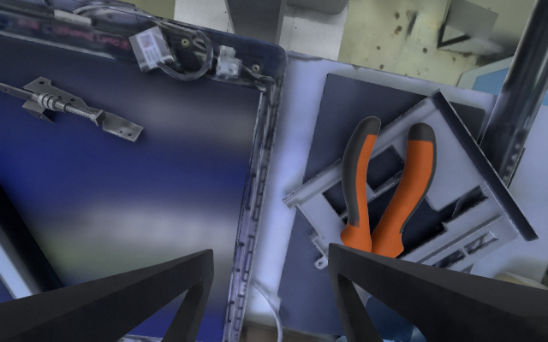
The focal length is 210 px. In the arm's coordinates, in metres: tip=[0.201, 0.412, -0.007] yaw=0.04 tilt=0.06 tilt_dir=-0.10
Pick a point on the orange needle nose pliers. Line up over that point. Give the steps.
Orange needle nose pliers: at (352, 234)
Where the gripper would land: (267, 207)
Offset right in the image ≈ 0.060 m
Offset up in the image ≈ -0.010 m
Image right, in the arm's axes = (cos(yaw), sin(yaw)) = (cos(0.04), sin(0.04)) = (0.999, 0.040)
Image up, in the arm's axes = (-sin(yaw), cos(yaw)) = (-0.040, 0.999)
Move = offset right × image right + offset up × image up = 0.060 × (0.999, 0.040) + (-0.010) × (-0.040, 0.999) = (0.060, -0.008) m
Goal = tip + move = (0.201, 0.412) + (0.060, -0.008) = (0.261, 0.404) m
Length of the move = √(0.060² + (-0.008)²) = 0.061 m
Lined up before moving (within 0.02 m)? 0.061 ≥ 0.02, so no
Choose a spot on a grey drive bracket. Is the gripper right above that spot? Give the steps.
Grey drive bracket: at (454, 174)
Where the gripper would land: (267, 207)
Offset right in the image ≈ 0.140 m
Offset up in the image ≈ 0.030 m
Image right, in the arm's axes = (cos(yaw), sin(yaw)) = (cos(0.04), sin(0.04)) = (0.999, 0.040)
Image up, in the arm's axes = (-sin(yaw), cos(yaw)) = (-0.040, 0.999)
Move = offset right × image right + offset up × image up = 0.140 × (0.999, 0.040) + 0.030 × (-0.040, 0.999) = (0.139, 0.036) m
Goal = tip + move = (0.201, 0.412) + (0.139, 0.036) = (0.340, 0.448) m
Length of the move = √(0.139² + 0.036²) = 0.144 m
Lined up (within 0.02 m)? 0.144 ≥ 0.02, so no
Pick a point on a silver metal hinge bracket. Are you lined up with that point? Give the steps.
Silver metal hinge bracket: at (38, 109)
Where the gripper would land: (267, 207)
Offset right in the image ≈ -0.143 m
Offset up in the image ≈ 0.076 m
Image right, in the arm's axes = (cos(yaw), sin(yaw)) = (cos(0.04), sin(0.04)) = (0.999, 0.040)
Image up, in the arm's axes = (-sin(yaw), cos(yaw)) = (-0.040, 0.999)
Move = offset right × image right + offset up × image up = -0.143 × (0.999, 0.040) + 0.076 × (-0.040, 0.999) = (-0.146, 0.070) m
Goal = tip + move = (0.201, 0.412) + (-0.146, 0.070) = (0.055, 0.482) m
Length of the move = √((-0.146)² + 0.070²) = 0.162 m
Lined up (within 0.02 m)? 0.162 ≥ 0.02, so no
